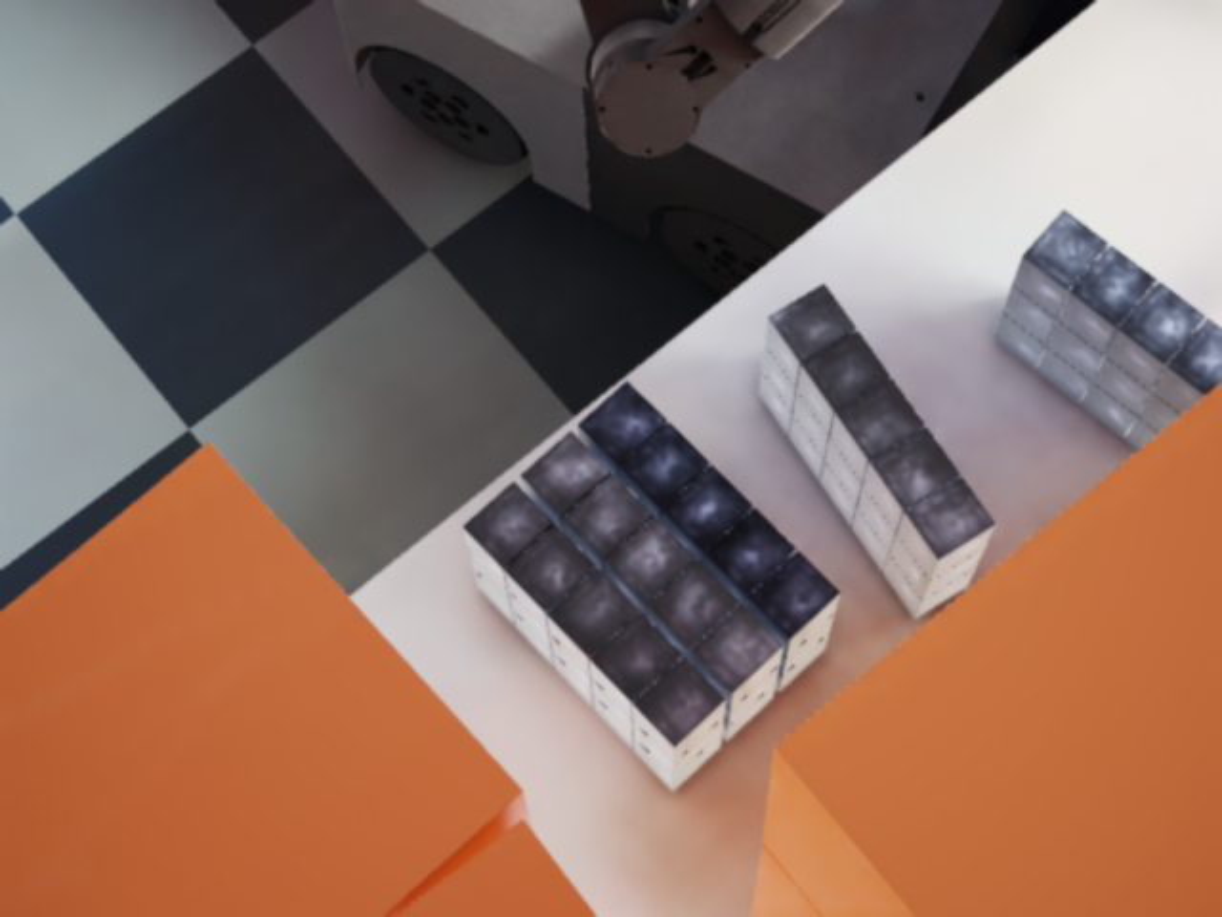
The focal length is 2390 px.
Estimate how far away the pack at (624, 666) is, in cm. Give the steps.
True size ≈ 21.8 cm
Edge pixels: (477, 512), (710, 756)
Apparent size = sqrt((710 - 477)^2 + (756 - 512)^2) = 337 px
Distance = focal length * true size / apparent size = 2390 * 21.8 / 337 = 154.6 cm
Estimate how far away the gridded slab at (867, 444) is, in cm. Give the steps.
True size ≈ 22.3 cm
Edge pixels: (775, 311), (966, 587)
Apparent size = sqrt((966 - 775)^2 + (587 - 311)^2) = 336 px
Distance = focal length * true size / apparent size = 2390 * 22.3 / 336 = 158.6 cm
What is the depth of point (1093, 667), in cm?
72.5
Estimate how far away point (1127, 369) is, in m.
1.540
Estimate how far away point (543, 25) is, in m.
2.171
